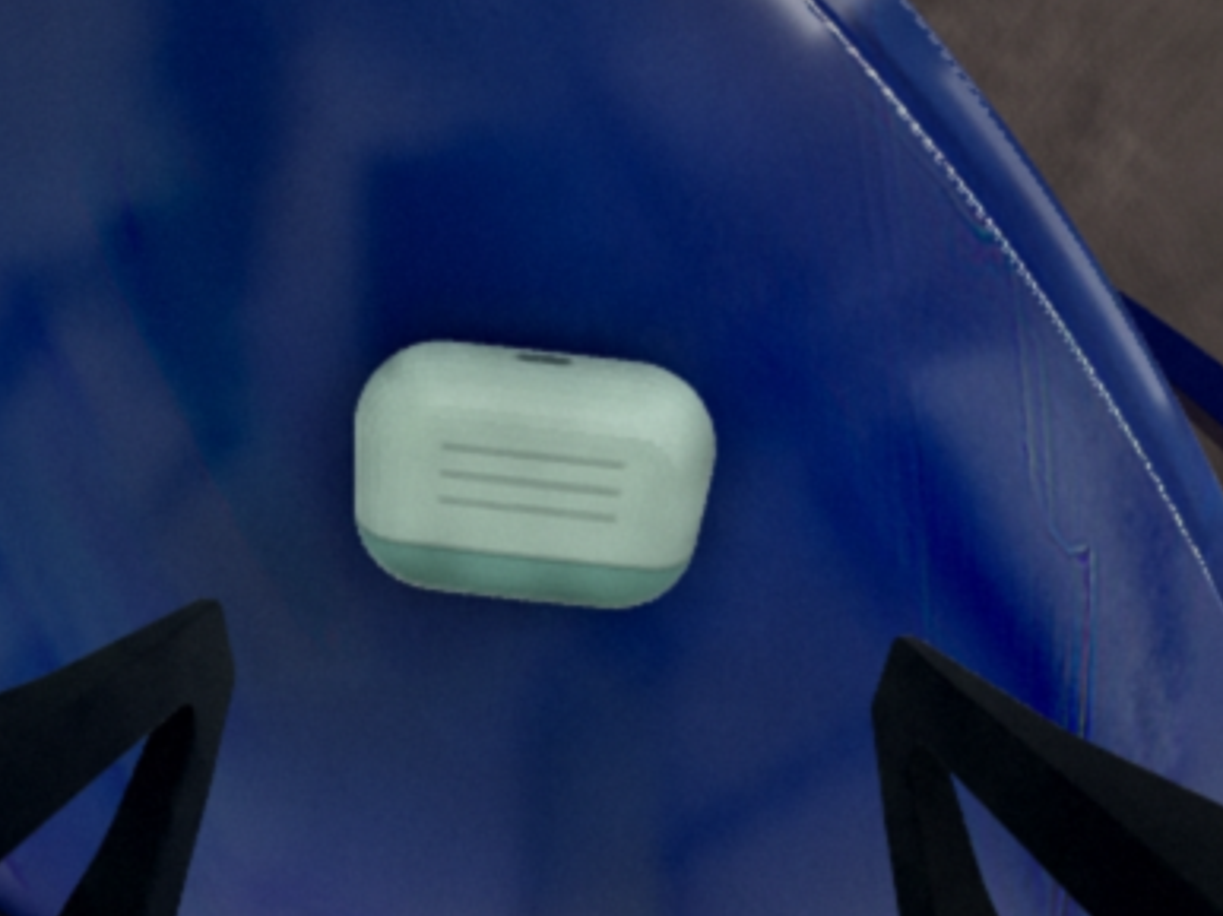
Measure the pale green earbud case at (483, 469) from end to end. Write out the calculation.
Real span ≈ 5.8 cm
Edge pixels: (354, 455), (706, 494)
Apparent span = √((706 − 354)² + (494 − 455)²) = 354 px
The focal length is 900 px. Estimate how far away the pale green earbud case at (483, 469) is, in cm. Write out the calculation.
Distance = focal length × real span ÷ apparent span = 900 × 5.8 ÷ 354 = 14.7 cm
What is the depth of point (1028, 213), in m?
0.14
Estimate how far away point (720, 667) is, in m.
0.19
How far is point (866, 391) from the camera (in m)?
0.16
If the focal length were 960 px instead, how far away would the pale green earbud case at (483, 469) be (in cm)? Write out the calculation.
Distance = focal length × real span ÷ apparent span = 960 × 5.8 ÷ 354 = 15.7 cm
